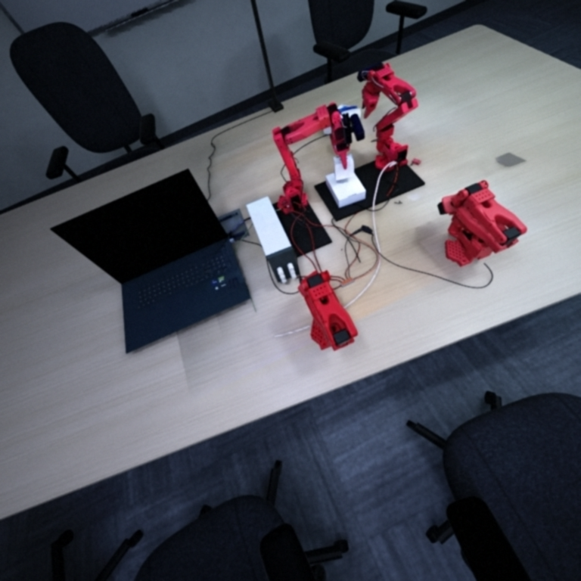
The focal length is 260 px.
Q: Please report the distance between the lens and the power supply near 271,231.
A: 28.5 in from the camera.
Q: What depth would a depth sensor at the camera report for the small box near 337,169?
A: The small box near 337,169 sits about 32.9 in away.
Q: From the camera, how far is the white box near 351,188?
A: 34.2 in from the camera.
